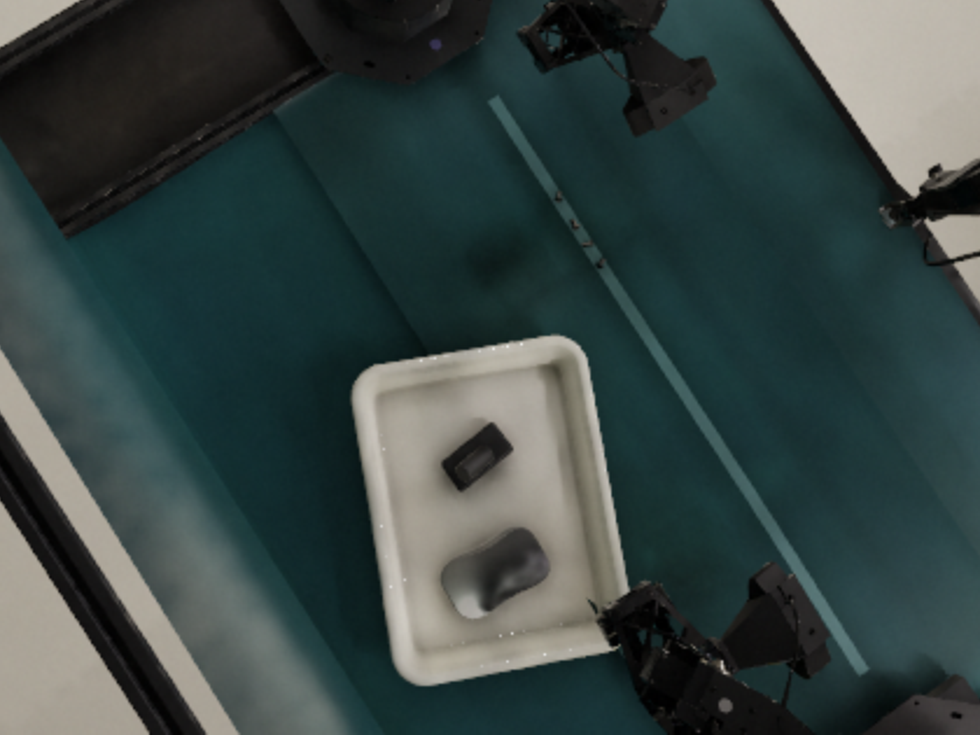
From this photo, how wide is the mouse? Report lengths in metres. Tell me briefly. Around 0.05 m, I'd say.
What is the length of the mouse at its widest or tallest, whichever is longer? Report lengths in metres. Tell me briefly. Estimated 0.10 m.
Say the depth of the dark grey block at (474, 456). Report lengths in metres. Tell me briefly. About 1.71 m.
